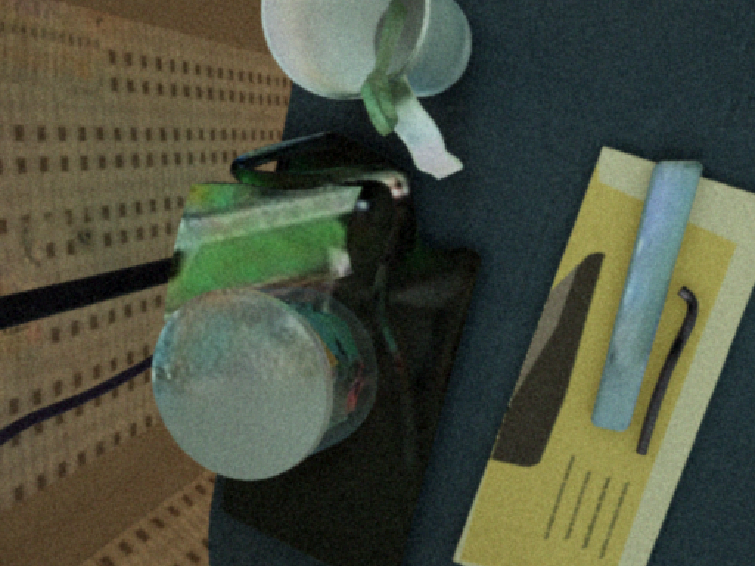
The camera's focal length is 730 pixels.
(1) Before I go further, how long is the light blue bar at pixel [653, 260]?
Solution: 147 millimeters
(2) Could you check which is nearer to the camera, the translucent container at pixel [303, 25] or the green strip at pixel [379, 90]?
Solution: the green strip
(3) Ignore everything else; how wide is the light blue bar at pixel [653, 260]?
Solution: 21 millimeters
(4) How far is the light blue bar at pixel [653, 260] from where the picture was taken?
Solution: 374 millimeters
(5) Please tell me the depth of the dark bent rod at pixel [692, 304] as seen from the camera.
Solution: 375 millimeters
